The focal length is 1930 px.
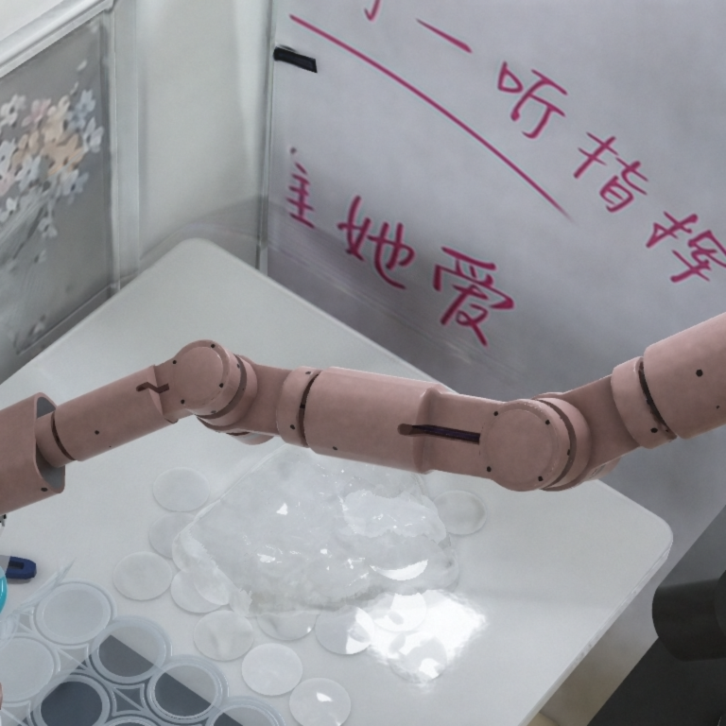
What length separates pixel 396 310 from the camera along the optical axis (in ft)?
7.025

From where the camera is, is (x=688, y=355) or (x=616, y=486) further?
(x=616, y=486)

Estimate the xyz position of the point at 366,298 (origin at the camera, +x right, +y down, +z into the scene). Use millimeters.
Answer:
(4, -73, 2161)

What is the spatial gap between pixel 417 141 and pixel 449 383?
1.134ft

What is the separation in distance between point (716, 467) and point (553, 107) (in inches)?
17.41

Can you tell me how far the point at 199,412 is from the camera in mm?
1457

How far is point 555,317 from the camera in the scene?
1.980 metres

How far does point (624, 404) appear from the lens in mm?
1371

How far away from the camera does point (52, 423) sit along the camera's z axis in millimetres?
1488

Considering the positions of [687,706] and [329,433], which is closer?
[687,706]

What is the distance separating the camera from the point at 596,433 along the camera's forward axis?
1407mm

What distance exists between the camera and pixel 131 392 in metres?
1.459

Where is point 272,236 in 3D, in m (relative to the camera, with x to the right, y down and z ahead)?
(-0.103, -0.144, 2.195)

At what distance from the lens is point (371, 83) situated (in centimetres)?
191.7

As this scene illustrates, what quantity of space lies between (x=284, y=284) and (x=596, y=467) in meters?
0.887

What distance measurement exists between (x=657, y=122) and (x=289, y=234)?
580 millimetres

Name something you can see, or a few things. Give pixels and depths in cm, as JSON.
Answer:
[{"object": "disc", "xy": [309, 711], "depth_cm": 164.5}]

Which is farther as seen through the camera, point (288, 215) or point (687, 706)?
point (288, 215)
